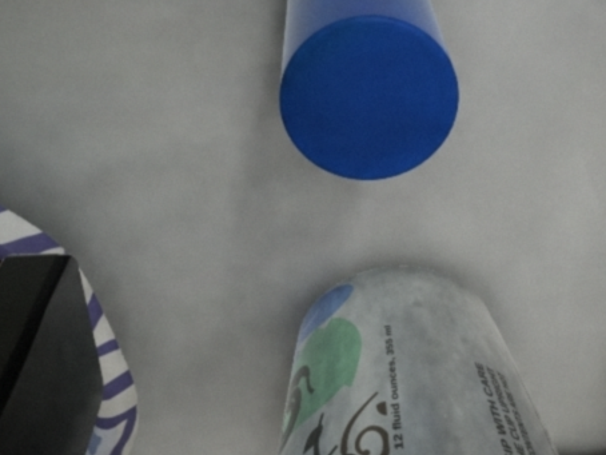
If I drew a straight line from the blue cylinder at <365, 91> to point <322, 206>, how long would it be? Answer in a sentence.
The vector from the blue cylinder at <365, 91> to point <322, 206> has a length of 8.6 cm.
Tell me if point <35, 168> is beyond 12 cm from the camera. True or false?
True
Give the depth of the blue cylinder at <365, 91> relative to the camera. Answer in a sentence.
The blue cylinder at <365, 91> appears at a camera distance of 13.1 cm.
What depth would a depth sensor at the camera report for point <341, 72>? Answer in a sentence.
The photo places point <341, 72> at a depth of 12.9 cm.
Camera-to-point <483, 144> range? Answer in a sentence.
From where the picture was taken, point <483, 144> is about 20.4 cm away.
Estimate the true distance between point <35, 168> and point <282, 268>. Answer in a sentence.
Measured in 3D, the distance from point <35, 168> to point <282, 268> is 7.1 cm.
